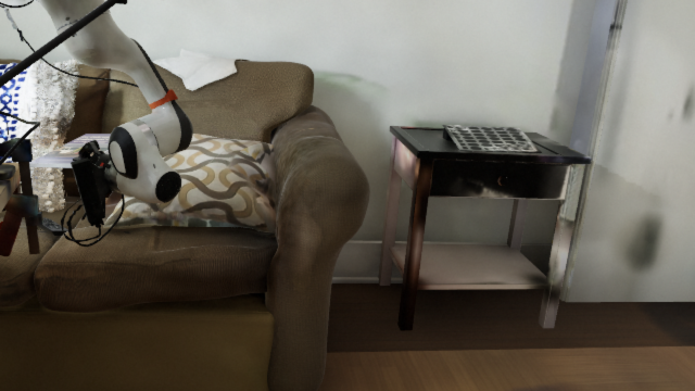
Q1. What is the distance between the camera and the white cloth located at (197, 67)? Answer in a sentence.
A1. From the viewpoint of this photo, the white cloth located at (197, 67) is 2.08 metres away.

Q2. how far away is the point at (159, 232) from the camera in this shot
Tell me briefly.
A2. The point at (159, 232) is at a depth of 1.66 metres.

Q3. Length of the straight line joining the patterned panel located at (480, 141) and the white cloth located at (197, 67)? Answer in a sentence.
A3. Measured in 3D, the distance from the patterned panel located at (480, 141) to the white cloth located at (197, 67) is 1.00 metres.

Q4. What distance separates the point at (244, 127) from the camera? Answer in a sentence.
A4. The point at (244, 127) lies at roughly 2.01 metres from the camera.

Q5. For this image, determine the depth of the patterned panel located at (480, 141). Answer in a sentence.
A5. Along the camera's viewing axis, the patterned panel located at (480, 141) is 2.17 metres out.

